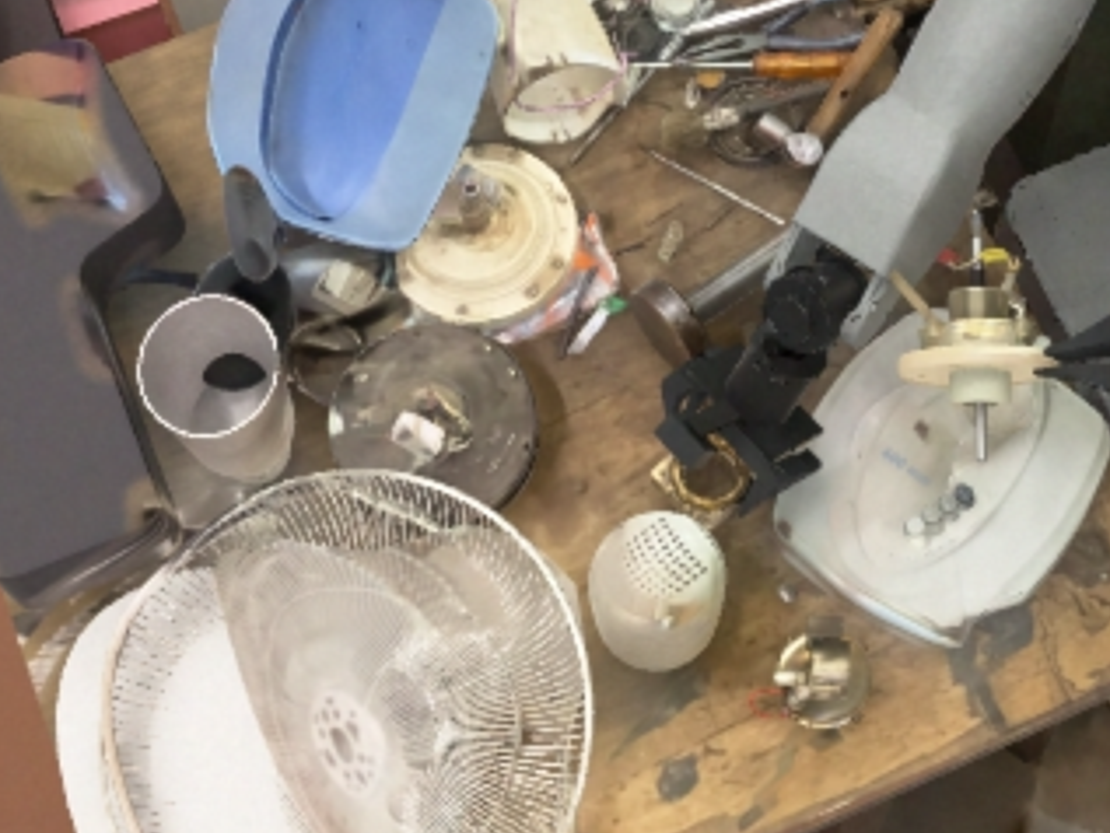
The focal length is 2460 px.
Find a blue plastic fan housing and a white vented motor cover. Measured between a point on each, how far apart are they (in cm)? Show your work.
Blue plastic fan housing: pixel (341, 138), depth ~ 210.2 cm
White vented motor cover: pixel (667, 596), depth ~ 191.1 cm
Difference in the image plane ~ 45.2 cm
Depth difference = 210.2 - 191.1 = 19.1 cm
Straight-line distance = sqrt(difference in the image plane**2 + depth difference**2) = sqrt(45.2**2 + 19.1**2) = 49.1 cm
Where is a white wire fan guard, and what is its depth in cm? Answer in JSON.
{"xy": [400, 729], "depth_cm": 198.2}
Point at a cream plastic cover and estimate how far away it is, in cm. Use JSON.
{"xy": [555, 50], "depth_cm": 212.9}
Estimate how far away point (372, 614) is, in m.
2.02
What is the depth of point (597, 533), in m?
2.08
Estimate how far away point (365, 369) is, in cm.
208.5
